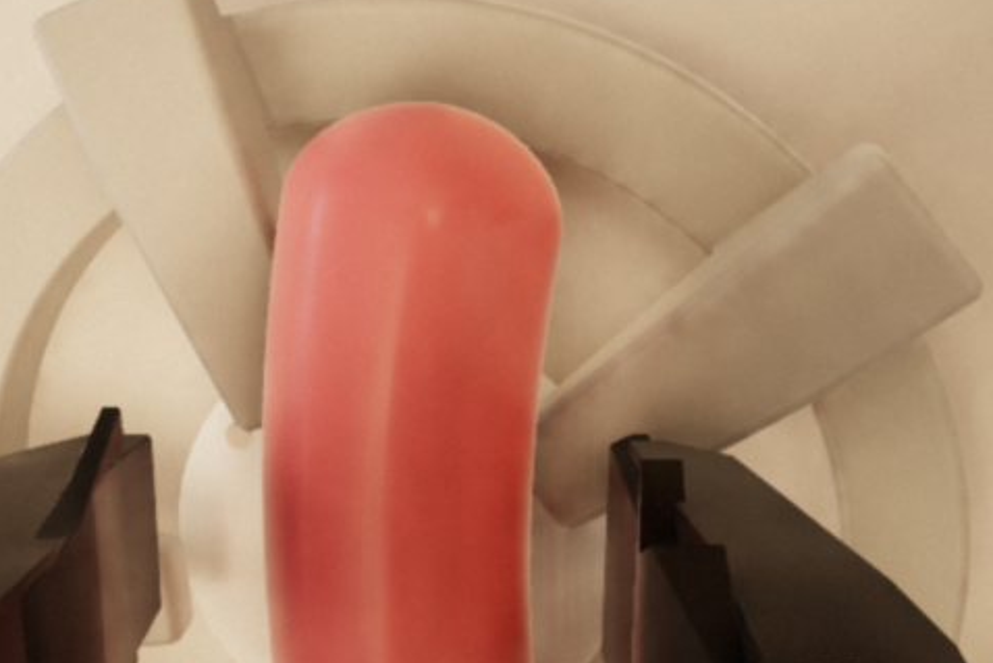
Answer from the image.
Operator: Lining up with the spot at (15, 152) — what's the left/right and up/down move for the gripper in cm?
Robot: 4.2 centimetres to the left and 3.4 centimetres up, then it's aligned.
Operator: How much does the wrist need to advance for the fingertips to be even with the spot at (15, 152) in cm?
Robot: Still 2.7 centimetres.
